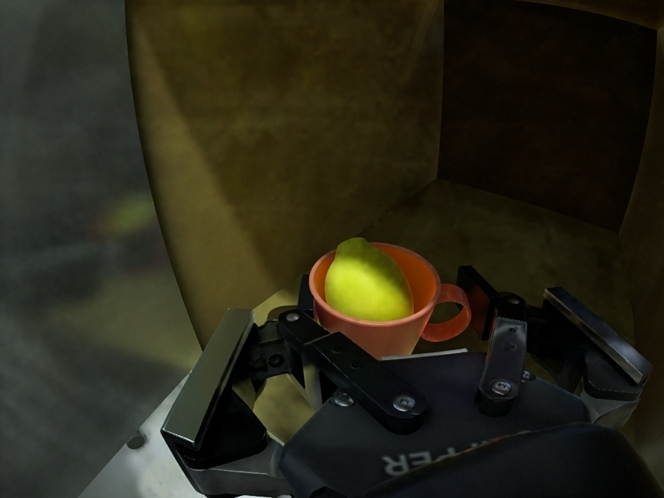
Q1. Depth-wise, pixel (314, 461) or pixel (609, 214): which comes first? Answer in a sentence.
A1. In the comparison between pixel (314, 461) and pixel (609, 214), the closer to the camera is pixel (314, 461).

Q2. Depth-wise, pixel (403, 126) or pixel (119, 446): which comes first? Answer in a sentence.
A2. In the comparison between pixel (403, 126) and pixel (119, 446), the closer to the camera is pixel (119, 446).

Q3. Depth-wise, pixel (432, 231) or pixel (315, 434): which comes first? Answer in a sentence.
A3. In the comparison between pixel (432, 231) and pixel (315, 434), the closer to the camera is pixel (315, 434).

